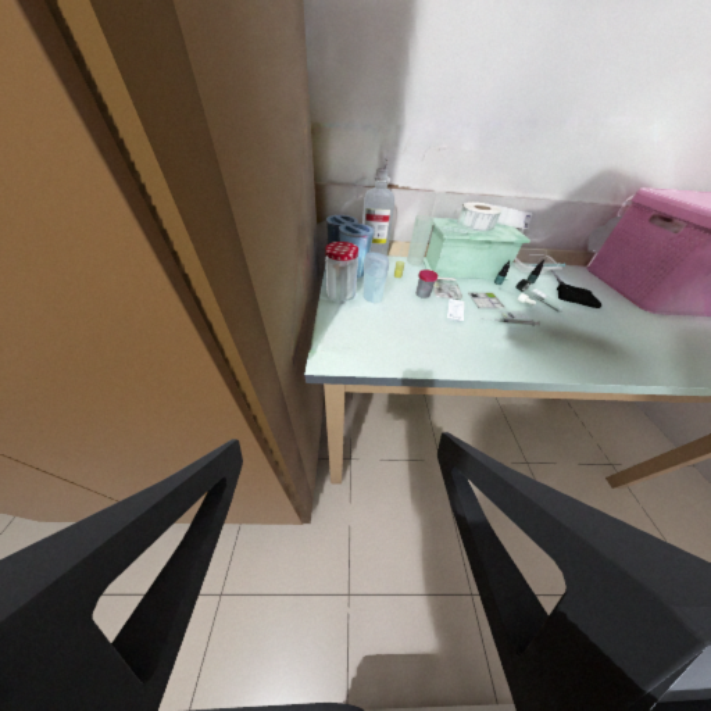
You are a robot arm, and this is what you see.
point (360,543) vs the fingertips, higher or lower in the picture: lower
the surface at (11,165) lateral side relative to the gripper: left
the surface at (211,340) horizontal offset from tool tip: 125 millimeters to the left
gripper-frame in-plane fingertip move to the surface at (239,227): 101 millimeters to the left / 104 millimeters up
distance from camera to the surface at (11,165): 126 millimeters
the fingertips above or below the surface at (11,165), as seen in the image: below
